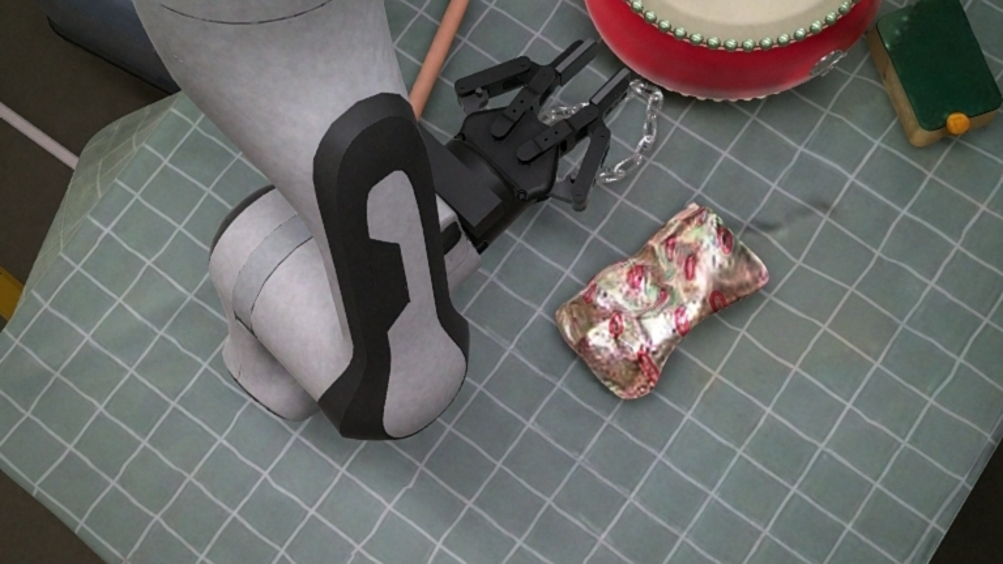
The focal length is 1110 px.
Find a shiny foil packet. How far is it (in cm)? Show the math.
Location: (700, 255)
Endpoints: (587, 364), (732, 231)
Apparent size = sqrt((732 - 587)^2 + (364 - 231)^2) = 197 px
Actual size ≈ 15.1 cm
Distance = focal length * actual size / apparent size = 1110 * 15.1 / 197 = 85.1 cm
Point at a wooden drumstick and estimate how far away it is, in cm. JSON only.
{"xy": [440, 51], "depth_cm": 93.4}
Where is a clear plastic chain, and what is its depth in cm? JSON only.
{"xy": [636, 159], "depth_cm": 90.4}
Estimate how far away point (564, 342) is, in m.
0.887
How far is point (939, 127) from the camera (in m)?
0.866
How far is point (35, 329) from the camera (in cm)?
92.4
